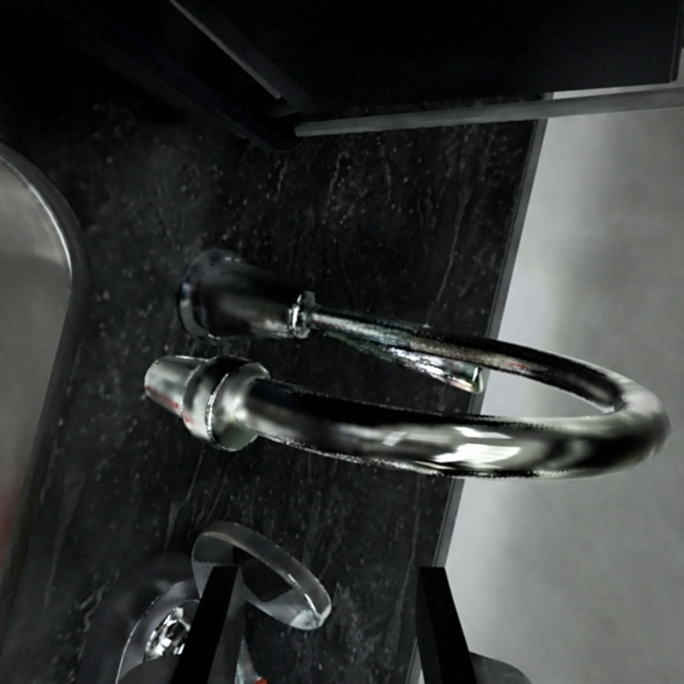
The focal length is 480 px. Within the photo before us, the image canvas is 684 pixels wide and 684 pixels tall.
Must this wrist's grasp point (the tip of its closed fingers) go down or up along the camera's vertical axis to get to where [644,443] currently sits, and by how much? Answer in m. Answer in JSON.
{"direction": "up", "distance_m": 0.053}

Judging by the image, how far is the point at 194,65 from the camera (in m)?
0.169

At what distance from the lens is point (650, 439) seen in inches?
2.90

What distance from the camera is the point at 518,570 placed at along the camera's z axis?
0.679 ft

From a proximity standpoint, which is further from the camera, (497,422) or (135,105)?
(135,105)

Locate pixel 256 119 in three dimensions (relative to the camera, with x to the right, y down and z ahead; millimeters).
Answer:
(-30, -77, 167)

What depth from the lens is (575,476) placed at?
67mm

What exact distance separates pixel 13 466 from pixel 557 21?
21.1cm

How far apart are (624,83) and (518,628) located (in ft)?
0.671

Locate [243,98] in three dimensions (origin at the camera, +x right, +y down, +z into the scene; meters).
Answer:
(-0.036, -0.089, 0.176)

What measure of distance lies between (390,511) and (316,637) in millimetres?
74

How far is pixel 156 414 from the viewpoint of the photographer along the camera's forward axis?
0.199 m

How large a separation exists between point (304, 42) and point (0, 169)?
0.114 metres

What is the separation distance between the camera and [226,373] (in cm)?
7.3

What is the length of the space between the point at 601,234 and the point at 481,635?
0.182 meters

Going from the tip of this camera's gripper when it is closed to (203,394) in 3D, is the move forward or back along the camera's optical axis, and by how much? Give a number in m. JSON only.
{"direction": "back", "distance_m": 0.059}

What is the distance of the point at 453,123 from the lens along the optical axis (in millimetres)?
132

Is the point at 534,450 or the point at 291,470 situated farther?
the point at 291,470

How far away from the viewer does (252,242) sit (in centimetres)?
22.7

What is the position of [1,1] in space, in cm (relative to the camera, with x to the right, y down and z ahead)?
(-9.1, -9.1, 13.0)

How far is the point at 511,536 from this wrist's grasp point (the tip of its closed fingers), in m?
0.111

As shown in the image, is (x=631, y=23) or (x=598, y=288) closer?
(x=631, y=23)

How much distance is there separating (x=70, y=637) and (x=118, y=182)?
17.1 centimetres

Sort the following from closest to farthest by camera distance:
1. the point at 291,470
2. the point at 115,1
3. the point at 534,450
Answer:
the point at 534,450 < the point at 115,1 < the point at 291,470

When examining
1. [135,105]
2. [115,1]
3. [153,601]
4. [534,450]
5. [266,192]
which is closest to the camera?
[534,450]

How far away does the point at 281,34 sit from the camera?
0.101m

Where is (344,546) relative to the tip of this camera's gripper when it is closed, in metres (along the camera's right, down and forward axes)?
(0.004, 0.030, 0.100)
